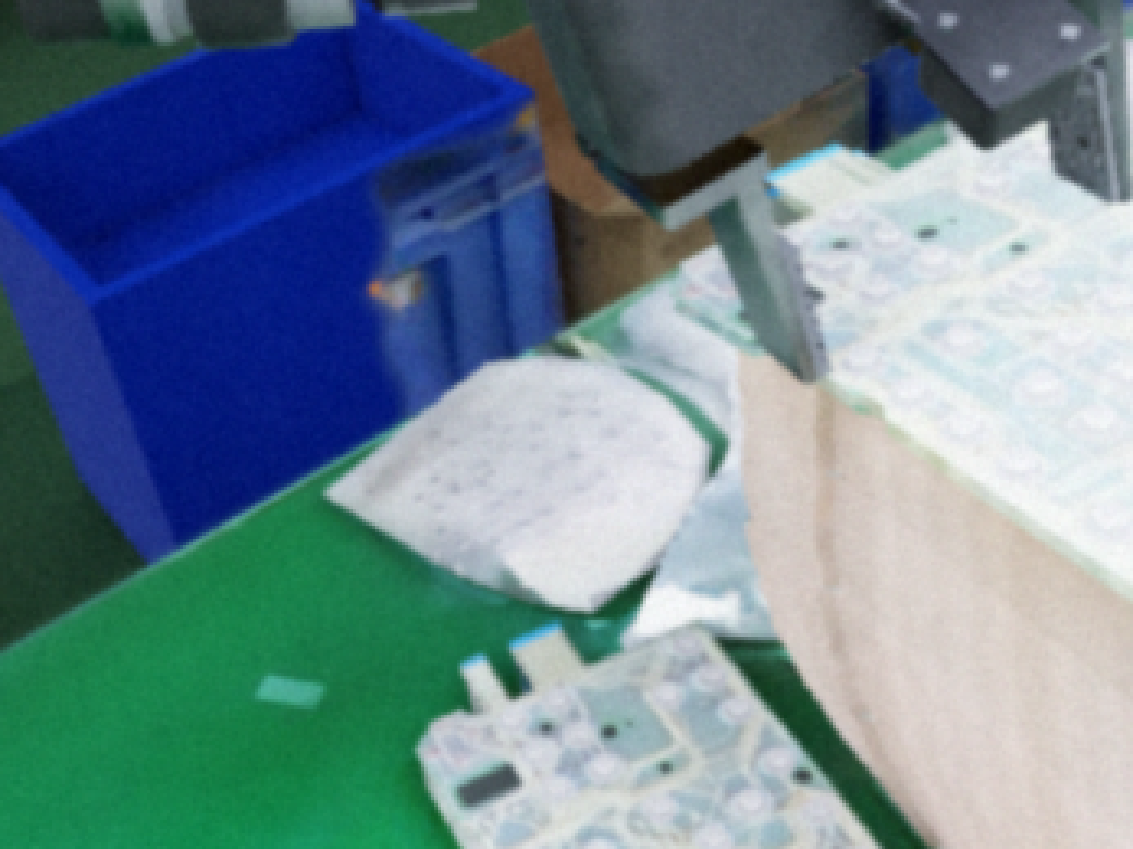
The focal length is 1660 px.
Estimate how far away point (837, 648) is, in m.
0.557
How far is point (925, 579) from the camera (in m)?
0.489
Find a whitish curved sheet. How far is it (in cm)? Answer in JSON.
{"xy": [478, 442], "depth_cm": 77.8}
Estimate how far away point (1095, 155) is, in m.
0.398
